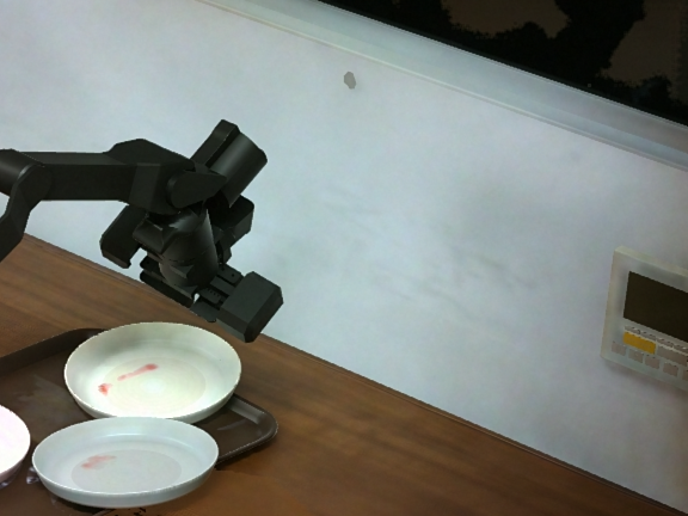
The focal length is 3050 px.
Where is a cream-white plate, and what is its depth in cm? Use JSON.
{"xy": [159, 354], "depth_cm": 325.2}
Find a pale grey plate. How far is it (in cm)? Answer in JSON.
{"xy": [123, 466], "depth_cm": 304.8}
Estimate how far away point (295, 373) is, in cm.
327.5
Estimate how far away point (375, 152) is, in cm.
316.9
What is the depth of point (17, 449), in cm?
307.6
